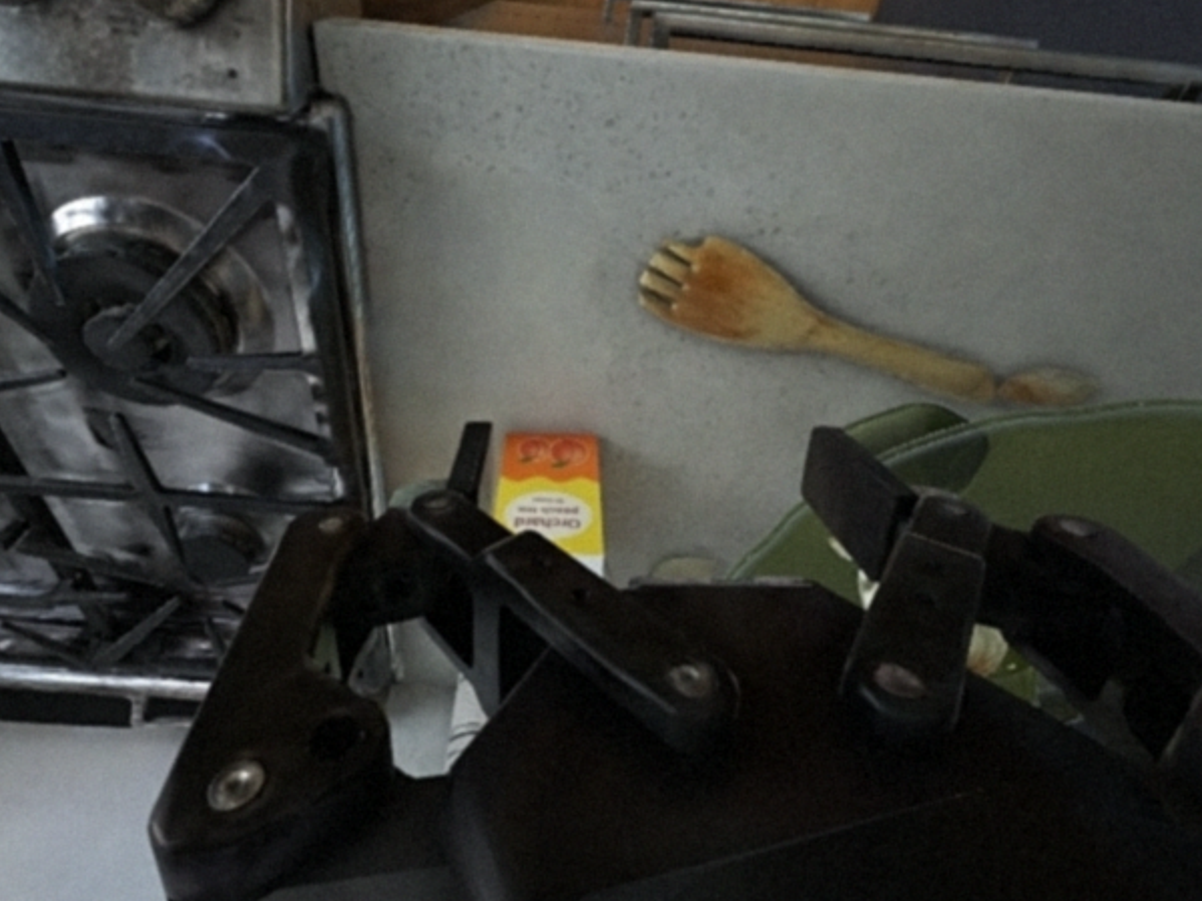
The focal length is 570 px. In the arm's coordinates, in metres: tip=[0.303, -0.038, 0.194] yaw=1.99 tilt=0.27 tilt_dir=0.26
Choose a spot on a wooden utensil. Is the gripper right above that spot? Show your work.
Wooden utensil: pixel (757, 304)
Spot straight below the gripper: (606, 212)
Gap right in the image: about 0.093 m
Gap up in the image: about -0.049 m
Image right, in the arm's axes = (cos(yaw), sin(yaw)) = (cos(1.99), sin(1.99)) = (-0.407, 0.913)
Image up, in the arm's axes = (-sin(yaw), cos(yaw)) = (-0.913, -0.407)
Move = gap right * image right + gap up * image up = 0.093 * (-0.407, 0.913) + (-0.049) * (-0.913, -0.407) = (0.007, 0.105) m
New position = tip + move = (0.303, -0.038) + (0.007, 0.105) = (0.310, 0.067) m
Length of the move = sqrt(0.007^2 + 0.105^2) = 0.105 m
Lined up (within 0.02 m)? 0.105 >= 0.02, so no
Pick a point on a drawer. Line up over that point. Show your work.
Drawer: pixel (719, 29)
Spot straight below the gripper: (606, 212)
Gap right in the image: about 0.063 m
Gap up in the image: about 0.085 m
Image right, in the arm's axes = (cos(yaw), sin(yaw)) = (cos(1.99), sin(1.99)) = (-0.407, 0.913)
Image up, in the arm's axes = (-sin(yaw), cos(yaw)) = (-0.913, -0.407)
Move = gap right * image right + gap up * image up = 0.063 * (-0.407, 0.913) + 0.085 * (-0.913, -0.407) = (-0.103, 0.023) m
New position = tip + move = (0.303, -0.038) + (-0.103, 0.023) = (0.200, -0.015) m
Length of the move = sqrt((-0.103)^2 + 0.023^2) = 0.106 m
Lined up to begin with (within 0.02 m)? 0.106 >= 0.02, so no
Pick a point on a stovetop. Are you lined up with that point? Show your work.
Stovetop: pixel (287, 157)
Spot straight below the gripper: (606, 212)
Gap right in the image: about -0.154 m
Gap up in the image: about 0.038 m
Image right, in the arm's axes = (cos(yaw), sin(yaw)) = (cos(1.99), sin(1.99)) = (-0.407, 0.913)
Image up, in the arm's axes = (-sin(yaw), cos(yaw)) = (-0.913, -0.407)
Move = gap right * image right + gap up * image up = -0.154 * (-0.407, 0.913) + 0.038 * (-0.913, -0.407) = (0.028, -0.156) m
New position = tip + move = (0.303, -0.038) + (0.028, -0.156) = (0.331, -0.194) m
Length of the move = sqrt(0.028^2 + (-0.156)^2) = 0.158 m
Lined up (within 0.02 m)? 0.158 >= 0.02, so no
